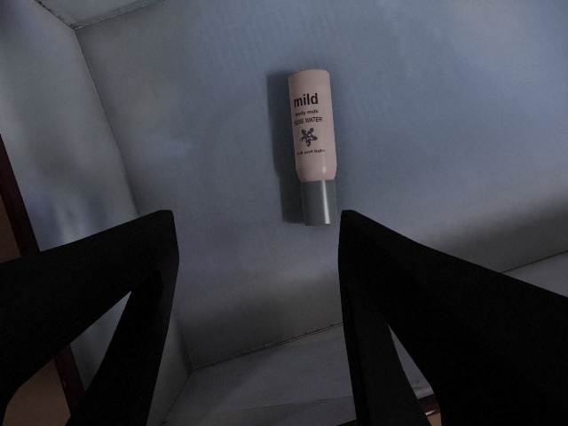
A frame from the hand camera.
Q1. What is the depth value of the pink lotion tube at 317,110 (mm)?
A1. It's about 204 mm away.

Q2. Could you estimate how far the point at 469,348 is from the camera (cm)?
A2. The camera is 3.7 cm from the point at 469,348.

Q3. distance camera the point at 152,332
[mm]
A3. The point at 152,332 sits about 85 mm away.

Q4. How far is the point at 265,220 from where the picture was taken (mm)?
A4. It's 225 mm away.

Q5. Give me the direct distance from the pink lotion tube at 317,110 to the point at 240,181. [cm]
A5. Approximately 5.3 cm.

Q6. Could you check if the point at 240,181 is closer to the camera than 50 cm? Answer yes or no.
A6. Yes

